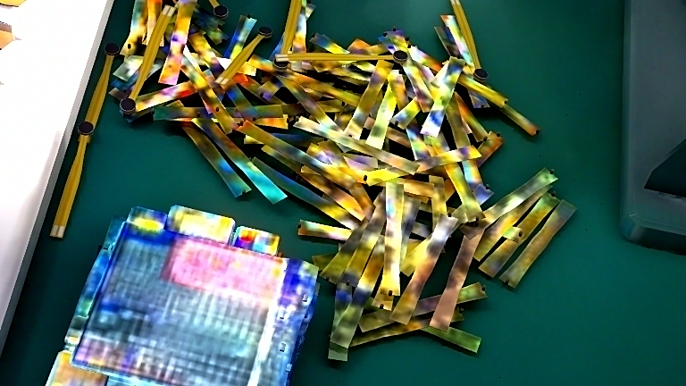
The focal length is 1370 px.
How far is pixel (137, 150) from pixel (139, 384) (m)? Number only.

0.078

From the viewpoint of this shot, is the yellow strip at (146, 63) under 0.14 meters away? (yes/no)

No

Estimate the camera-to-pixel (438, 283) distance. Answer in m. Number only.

0.313

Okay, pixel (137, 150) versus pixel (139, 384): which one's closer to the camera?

pixel (139, 384)

